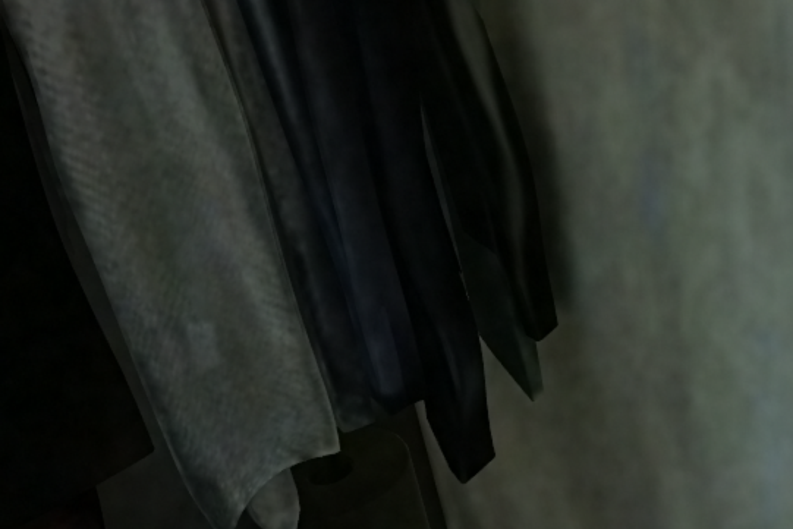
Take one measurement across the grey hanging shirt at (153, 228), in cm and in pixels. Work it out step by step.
Actual span ≈ 7.2 cm
Edges: (89, 250), (266, 191)
Apparent span = √((266 − 89)² + (250 − 191)²) = 187 px
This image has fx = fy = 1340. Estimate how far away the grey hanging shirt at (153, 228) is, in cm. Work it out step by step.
Depth = focal length × actual span / apparent span = 1340 × 7.2 / 187 = 51.6 cm
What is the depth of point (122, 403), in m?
0.574
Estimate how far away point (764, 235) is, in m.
0.360
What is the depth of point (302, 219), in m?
0.546
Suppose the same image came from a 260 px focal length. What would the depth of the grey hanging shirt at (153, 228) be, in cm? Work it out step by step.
Depth = focal length × actual span / apparent span = 260 × 7.2 / 187 = 10.0 cm
